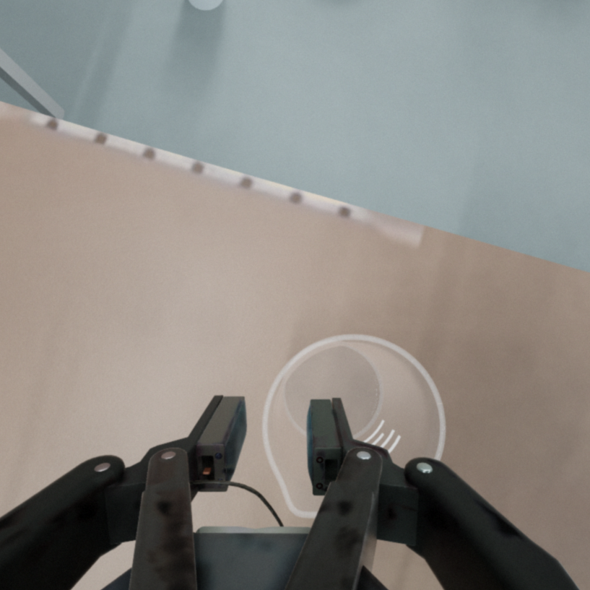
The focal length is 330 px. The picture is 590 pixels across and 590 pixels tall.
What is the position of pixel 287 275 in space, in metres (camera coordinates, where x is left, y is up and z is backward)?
(0.006, 0.013, -0.251)

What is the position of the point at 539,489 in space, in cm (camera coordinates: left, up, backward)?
(-17.8, -14.2, -22.8)

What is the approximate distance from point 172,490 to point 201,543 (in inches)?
0.73

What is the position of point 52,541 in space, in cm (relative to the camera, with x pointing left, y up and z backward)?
(6.2, -6.3, -8.1)

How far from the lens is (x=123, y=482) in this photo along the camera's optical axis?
99 mm

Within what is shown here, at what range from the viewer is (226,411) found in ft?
0.480

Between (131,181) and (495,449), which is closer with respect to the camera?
(495,449)

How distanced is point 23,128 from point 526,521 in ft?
1.566

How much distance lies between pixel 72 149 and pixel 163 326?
6.05 inches

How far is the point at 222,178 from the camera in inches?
10.32

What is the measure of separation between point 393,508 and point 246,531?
1.83 inches

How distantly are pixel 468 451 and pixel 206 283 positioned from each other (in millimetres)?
230

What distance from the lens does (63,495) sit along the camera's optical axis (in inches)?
3.46

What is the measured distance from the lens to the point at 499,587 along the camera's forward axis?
6.4 centimetres

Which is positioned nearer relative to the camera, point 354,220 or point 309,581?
point 309,581

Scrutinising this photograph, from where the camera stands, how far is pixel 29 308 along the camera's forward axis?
0.250 meters

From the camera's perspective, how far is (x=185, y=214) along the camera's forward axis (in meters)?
0.259

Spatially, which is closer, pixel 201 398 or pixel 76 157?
pixel 201 398

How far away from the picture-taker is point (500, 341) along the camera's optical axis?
243 mm

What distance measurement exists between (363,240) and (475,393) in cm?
14.2

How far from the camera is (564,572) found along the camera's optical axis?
0.064m
